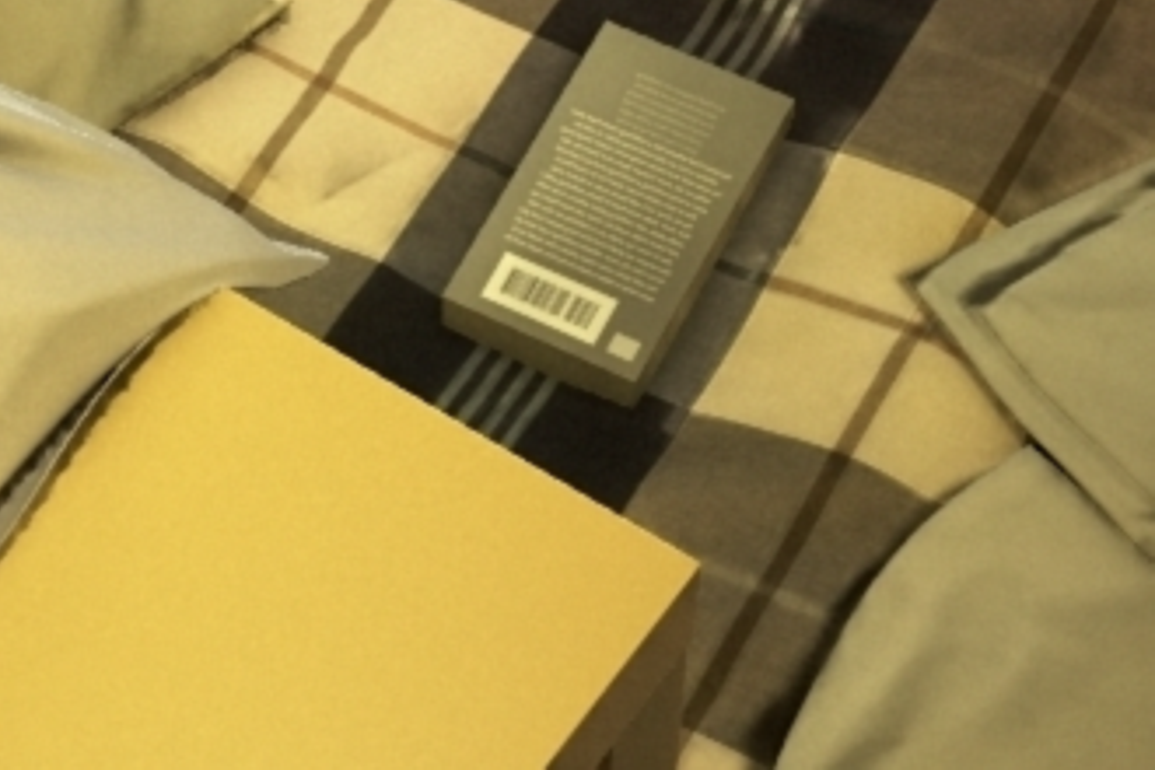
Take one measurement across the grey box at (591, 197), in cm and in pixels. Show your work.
Real size ~ 10.3 cm
Endpoints: (521, 158), (713, 265)
Apparent size = sqrt((713 - 521)**2 + (265 - 158)**2) = 220 px
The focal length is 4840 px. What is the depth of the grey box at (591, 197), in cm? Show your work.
Depth = focal length * real size / apparent size = 4840 * 10.3 / 220 = 226.6 cm
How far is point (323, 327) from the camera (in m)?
2.26
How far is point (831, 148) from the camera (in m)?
2.29
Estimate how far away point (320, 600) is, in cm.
167.9
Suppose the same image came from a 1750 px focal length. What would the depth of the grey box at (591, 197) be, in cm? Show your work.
Depth = focal length * real size / apparent size = 1750 * 10.3 / 220 = 81.9 cm
